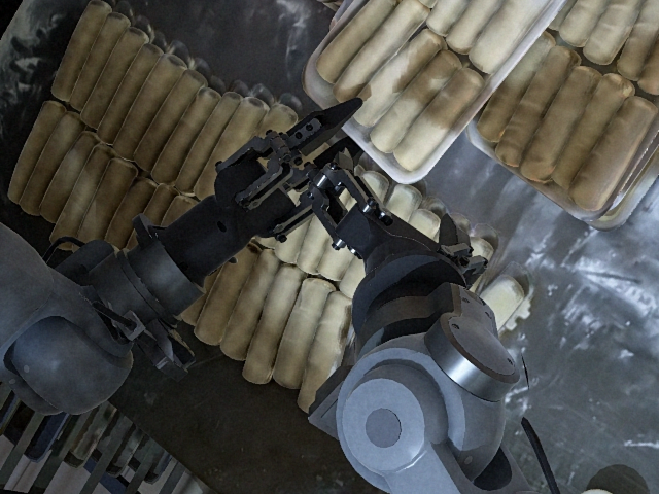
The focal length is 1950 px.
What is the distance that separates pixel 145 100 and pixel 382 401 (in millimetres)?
669

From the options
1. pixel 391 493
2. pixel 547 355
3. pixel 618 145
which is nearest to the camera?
pixel 391 493

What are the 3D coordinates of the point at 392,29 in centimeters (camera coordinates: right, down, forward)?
(4.8, -16.4, 147.0)

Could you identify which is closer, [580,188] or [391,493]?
[391,493]

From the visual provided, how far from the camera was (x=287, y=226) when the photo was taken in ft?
4.97

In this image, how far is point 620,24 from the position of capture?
4.586ft

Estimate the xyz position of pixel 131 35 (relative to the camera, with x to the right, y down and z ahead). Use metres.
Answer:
(-0.175, -0.187, 1.720)

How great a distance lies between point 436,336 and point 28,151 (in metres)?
0.75

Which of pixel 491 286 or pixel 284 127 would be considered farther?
pixel 284 127

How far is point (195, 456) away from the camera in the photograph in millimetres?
1626

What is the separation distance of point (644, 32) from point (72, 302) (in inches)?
18.14

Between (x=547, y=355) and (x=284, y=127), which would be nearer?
(x=547, y=355)

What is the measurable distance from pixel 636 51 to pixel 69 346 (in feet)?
1.53

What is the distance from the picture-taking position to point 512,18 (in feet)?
4.65

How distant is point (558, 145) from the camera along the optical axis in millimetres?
1408

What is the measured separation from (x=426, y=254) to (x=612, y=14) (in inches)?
11.52

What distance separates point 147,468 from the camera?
2.40m

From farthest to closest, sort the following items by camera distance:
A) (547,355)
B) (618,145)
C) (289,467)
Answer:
1. (289,467)
2. (547,355)
3. (618,145)

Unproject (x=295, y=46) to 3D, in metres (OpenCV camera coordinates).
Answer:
(-0.029, -0.170, 1.655)

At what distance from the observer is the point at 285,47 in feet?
5.45

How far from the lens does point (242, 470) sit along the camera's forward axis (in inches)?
62.96

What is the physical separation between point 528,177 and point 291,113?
279 mm

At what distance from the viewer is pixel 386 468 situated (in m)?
1.09
